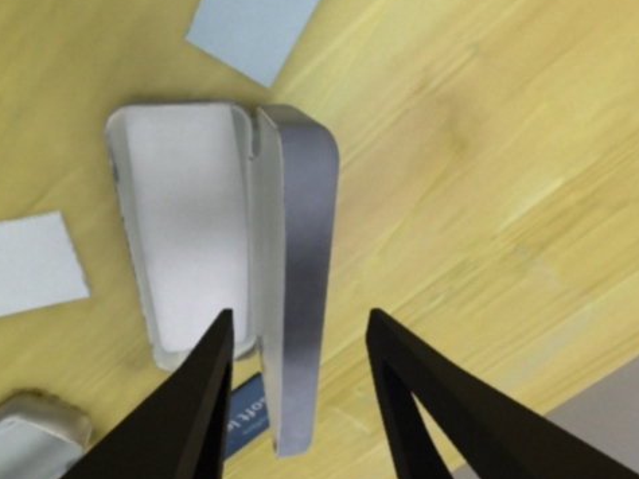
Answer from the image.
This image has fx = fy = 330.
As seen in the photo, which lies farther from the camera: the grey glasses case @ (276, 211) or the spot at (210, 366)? The grey glasses case @ (276, 211).
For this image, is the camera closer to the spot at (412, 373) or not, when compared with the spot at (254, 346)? Yes.
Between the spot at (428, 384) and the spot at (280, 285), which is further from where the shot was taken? The spot at (280, 285).
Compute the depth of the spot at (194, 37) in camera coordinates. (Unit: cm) 12.6 centimeters.
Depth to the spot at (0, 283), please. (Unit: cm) 14.7 centimeters.
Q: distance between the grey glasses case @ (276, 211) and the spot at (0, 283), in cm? 14.8 centimeters.
